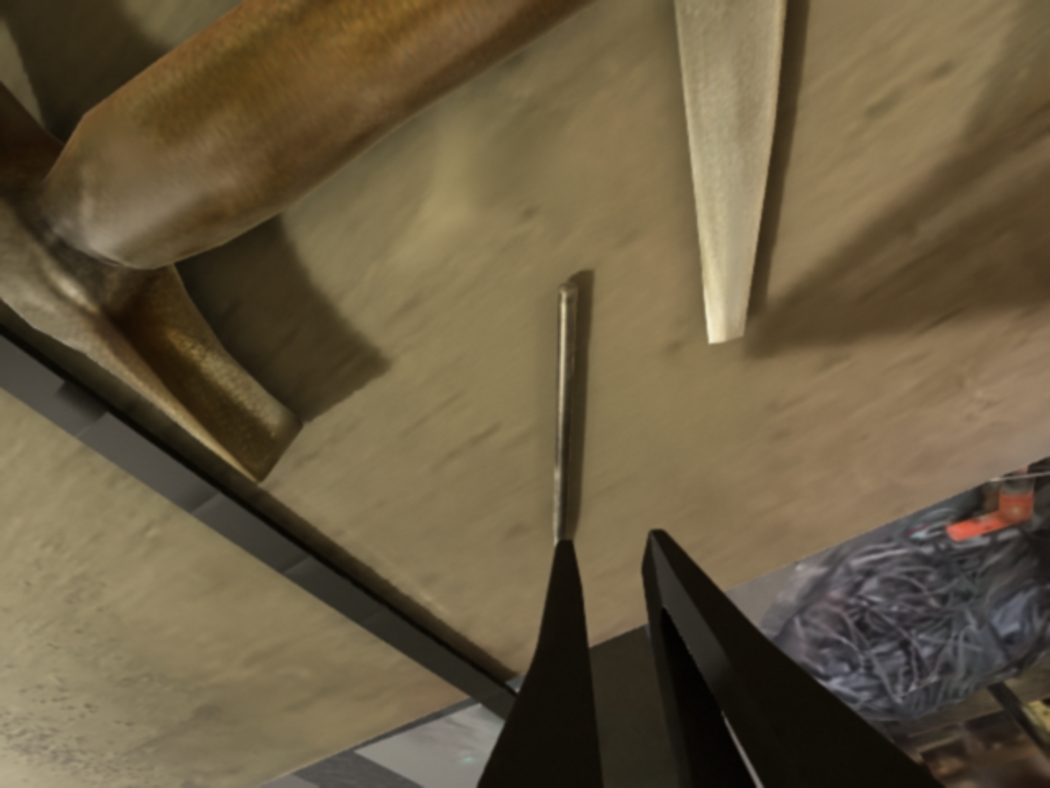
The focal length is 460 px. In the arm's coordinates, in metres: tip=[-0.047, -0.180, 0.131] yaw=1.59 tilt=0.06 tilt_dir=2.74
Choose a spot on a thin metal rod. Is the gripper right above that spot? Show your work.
Thin metal rod: at (561, 494)
Spot straight below the gripper: (581, 435)
Gap right in the image ≈ -0.005 m
Gap up in the image ≈ -0.019 m
Image right, in the arm's axes = (cos(yaw), sin(yaw)) = (cos(1.59), sin(1.59)) = (-0.019, 1.000)
Image up, in the arm's axes = (-sin(yaw), cos(yaw)) = (-1.000, -0.019)
Move = gap right * image right + gap up * image up = -0.005 * (-0.019, 1.000) + (-0.019) * (-1.000, -0.019) = (0.019, -0.005) m
Target = tip + move = (-0.047, -0.180) + (0.019, -0.005) = (-0.028, -0.185) m
Length of the move = sqrt(0.019^2 + (-0.005)^2) = 0.01965 m
Lined up (within 0.02 m)? 0.01965 < 0.02, so yes
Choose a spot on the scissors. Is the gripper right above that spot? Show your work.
Scissors: at (737, 66)
Spot straight below the gripper: (581, 435)
Gap right in the image ≈ 0.025 m
Gap up in the image ≈ 0.093 m
Image right, in the arm's axes = (cos(yaw), sin(yaw)) = (cos(1.59), sin(1.59)) = (-0.019, 1.000)
Image up, in the arm's axes = (-sin(yaw), cos(yaw)) = (-1.000, -0.019)
Move = gap right * image right + gap up * image up = 0.025 * (-0.019, 1.000) + 0.093 * (-1.000, -0.019) = (-0.093, 0.023) m
Target = tip + move = (-0.047, -0.180) + (-0.093, 0.023) = (-0.140, -0.157) m
Length of the move = sqrt((-0.093)^2 + 0.023^2) = 0.096 m
Lined up (within 0.02 m)? 0.096 >= 0.02, so no
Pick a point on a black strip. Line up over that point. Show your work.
Black strip: at (141, 453)
Spot straight below the gripper: (581, 435)
Gap right in the image ≈ -0.130 m
Gap up in the image ≈ -0.001 m
Image right, in the arm's axes = (cos(yaw), sin(yaw)) = (cos(1.59), sin(1.59)) = (-0.019, 1.000)
Image up, in the arm's axes = (-sin(yaw), cos(yaw)) = (-1.000, -0.019)
Move = gap right * image right + gap up * image up = -0.130 * (-0.019, 1.000) + (-0.001) * (-1.000, -0.019) = (0.003, -0.130) m
Target = tip + move = (-0.047, -0.180) + (0.003, -0.130) = (-0.044, -0.310) m
Length of the move = sqrt(0.003^2 + (-0.130)^2) = 0.130 m
Lined up before moving (within 0.02 m)? 0.130 >= 0.02, so no
